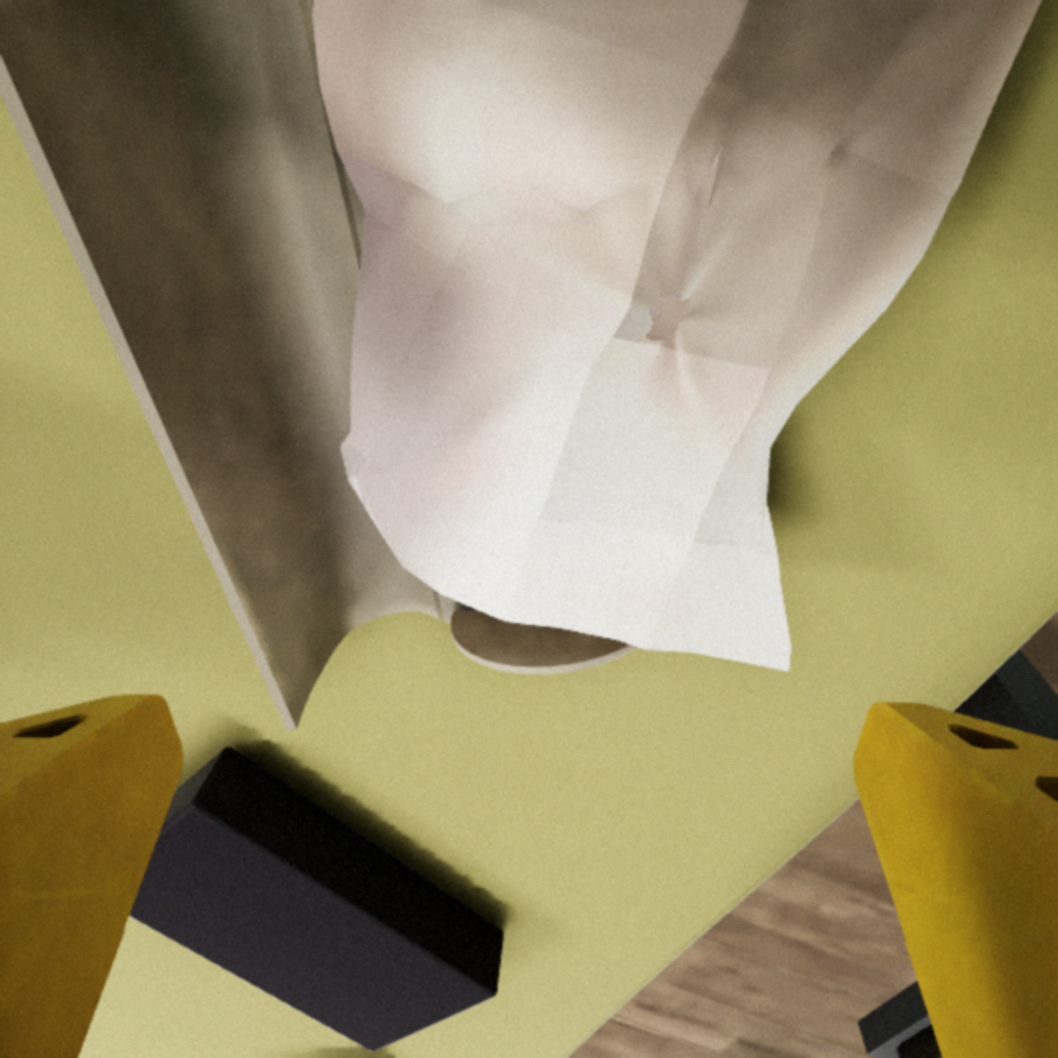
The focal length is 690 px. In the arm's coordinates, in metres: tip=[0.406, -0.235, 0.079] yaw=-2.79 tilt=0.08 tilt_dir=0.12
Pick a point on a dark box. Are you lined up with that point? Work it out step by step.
Dark box: at (376, 916)
Where the gripper would land: (541, 526)
Error right in the image: about -0.057 m
Error up in the image: about -0.174 m
Image right, in the arm's axes = (cos(yaw), sin(yaw)) = (cos(-2.79), sin(-2.79)) = (-0.939, -0.344)
Image up, in the arm's axes = (-sin(yaw), cos(yaw)) = (0.344, -0.939)
Move = error right * image right + error up * image up = -0.057 * (-0.939, -0.344) + (-0.174) * (0.344, -0.939) = (-0.006, 0.183) m
Goal = tip + move = (0.406, -0.235) + (-0.006, 0.183) = (0.400, -0.052) m
Distance to move = sqrt((-0.006)^2 + 0.183^2) = 0.183 m
Lined up (within 0.02 m)? 0.183 >= 0.02, so no
